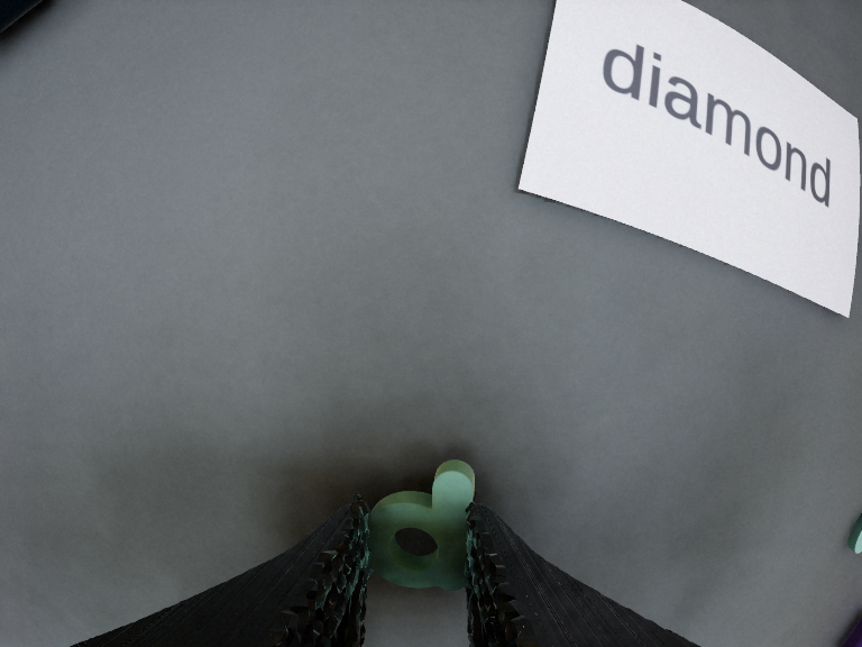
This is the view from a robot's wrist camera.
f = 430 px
Q: lateral offset of the white word card at (658, 106) from the end effector's fingertips. Say it as you would aloud. Six centimetres right
Ignoring left-right and up-down, how far ahead of the fingers along the gripper's axis is the white word card at (658, 106)? Say it as you would aloud. Three centimetres
To have my jaws aim straight at the white word card at (658, 106), which way in my camera view: up or down? Up
